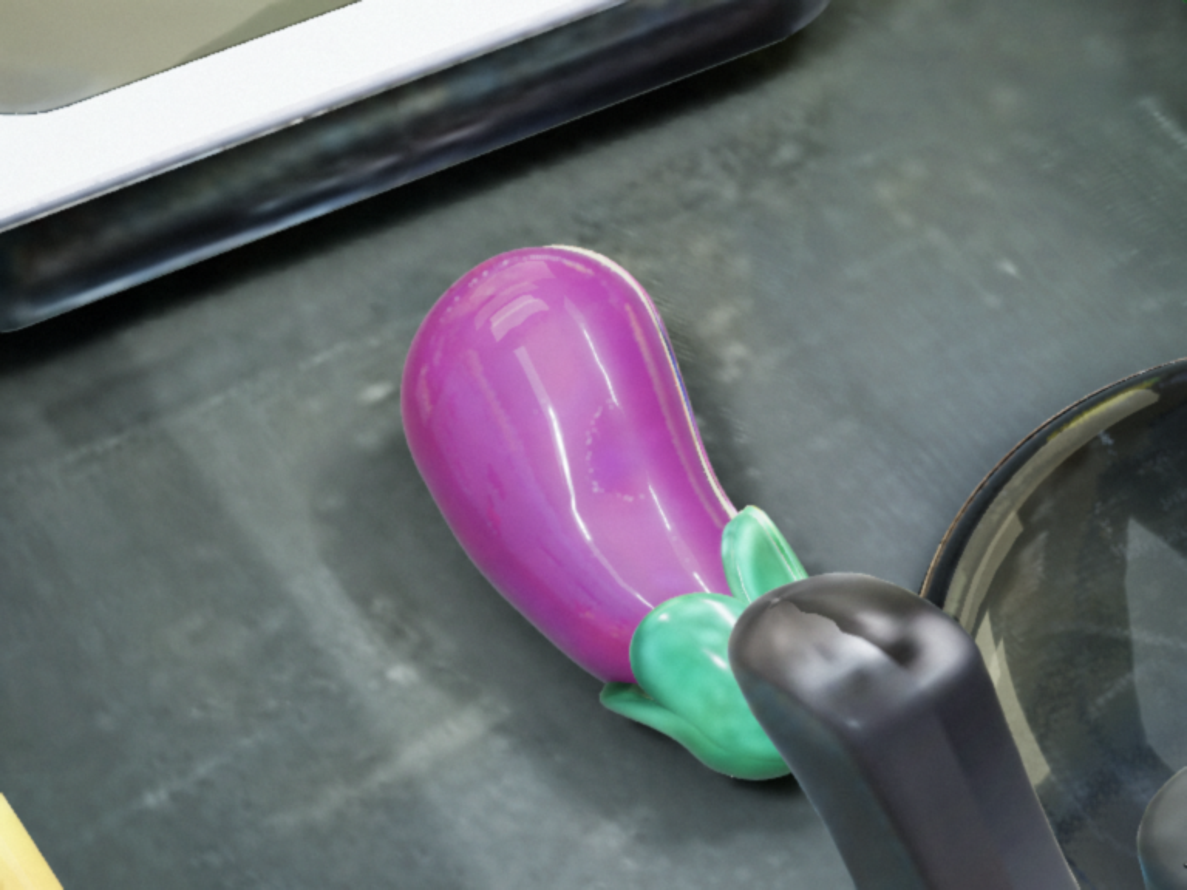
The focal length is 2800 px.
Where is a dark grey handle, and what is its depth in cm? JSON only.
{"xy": [901, 765], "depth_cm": 17.3}
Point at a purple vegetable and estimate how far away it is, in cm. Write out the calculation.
Location: (628, 509)
Opposite edges: (468, 271), (745, 778)
Size in pixels = √((745 - 468)² + (778 - 271)²) = 578 px
Physical size ≈ 7.1 cm
Distance from the camera = focal length × physical size / size in pixels = 2800 × 7.1 / 578 = 34.4 cm
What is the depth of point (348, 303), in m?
0.392
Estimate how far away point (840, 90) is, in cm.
41.5
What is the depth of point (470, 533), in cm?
34.3
